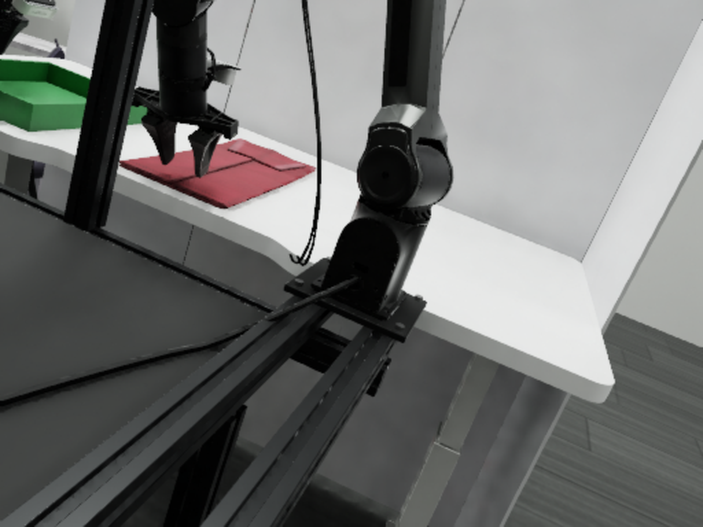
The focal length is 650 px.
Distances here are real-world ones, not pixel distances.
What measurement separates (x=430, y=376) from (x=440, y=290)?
0.634 m

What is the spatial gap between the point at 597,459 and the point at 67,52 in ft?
6.459

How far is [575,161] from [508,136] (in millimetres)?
135

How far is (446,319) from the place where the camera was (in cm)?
75.6

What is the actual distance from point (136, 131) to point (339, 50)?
45.6cm

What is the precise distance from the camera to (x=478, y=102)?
126.5 centimetres

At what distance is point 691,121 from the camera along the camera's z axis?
3.006 feet

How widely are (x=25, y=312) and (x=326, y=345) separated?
255 millimetres

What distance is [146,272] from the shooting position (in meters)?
0.610

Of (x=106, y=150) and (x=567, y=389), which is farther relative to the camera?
(x=567, y=389)

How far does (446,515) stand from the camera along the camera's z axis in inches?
59.42

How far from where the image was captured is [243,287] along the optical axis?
1.505 metres

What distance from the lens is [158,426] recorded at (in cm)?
38.5

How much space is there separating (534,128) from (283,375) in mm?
785

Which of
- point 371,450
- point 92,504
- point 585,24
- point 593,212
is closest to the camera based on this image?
point 92,504

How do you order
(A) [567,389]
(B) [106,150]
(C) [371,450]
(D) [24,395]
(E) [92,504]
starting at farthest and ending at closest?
(C) [371,450] > (A) [567,389] > (B) [106,150] > (D) [24,395] > (E) [92,504]

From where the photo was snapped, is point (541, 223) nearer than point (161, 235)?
Yes

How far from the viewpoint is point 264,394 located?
1561 millimetres

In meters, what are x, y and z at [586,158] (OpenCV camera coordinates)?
(0.447, -0.199, 1.237)

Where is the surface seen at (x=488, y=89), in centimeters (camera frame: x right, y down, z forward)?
(26.3, -33.5, 125.5)

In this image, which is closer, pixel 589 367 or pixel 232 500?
pixel 232 500

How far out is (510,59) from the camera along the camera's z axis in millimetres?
1230

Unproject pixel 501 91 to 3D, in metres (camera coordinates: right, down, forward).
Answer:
(0.288, -0.330, 1.248)
